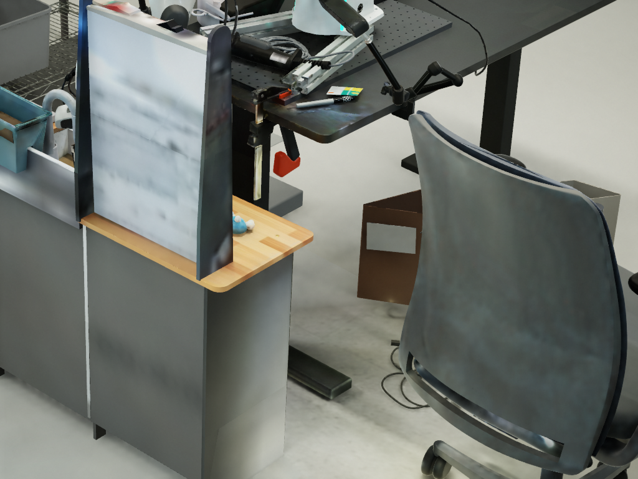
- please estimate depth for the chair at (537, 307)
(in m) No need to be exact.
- 3.0 metres
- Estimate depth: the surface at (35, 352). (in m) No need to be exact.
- 3.9 metres
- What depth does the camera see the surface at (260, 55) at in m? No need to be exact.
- 3.8 metres
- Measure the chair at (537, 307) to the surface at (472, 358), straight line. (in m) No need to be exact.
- 0.2 metres
